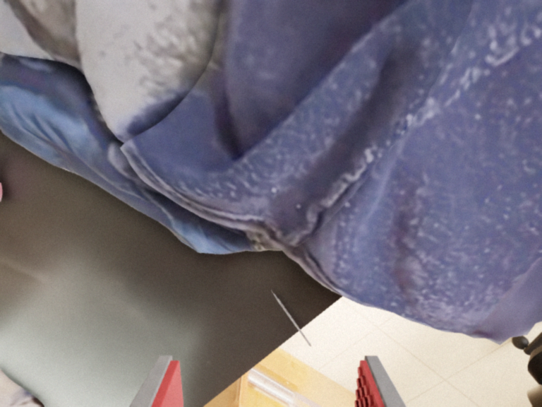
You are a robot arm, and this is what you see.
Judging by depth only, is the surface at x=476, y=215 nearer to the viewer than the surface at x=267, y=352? Yes.
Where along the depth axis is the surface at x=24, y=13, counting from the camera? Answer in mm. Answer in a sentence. Measured from the camera, the surface at x=24, y=13 is 87 mm away.
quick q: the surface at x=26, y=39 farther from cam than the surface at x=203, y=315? No.
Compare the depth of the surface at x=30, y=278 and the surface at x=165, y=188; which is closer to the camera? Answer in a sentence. Checking the surface at x=30, y=278 against the surface at x=165, y=188, the one with less depth is the surface at x=165, y=188.
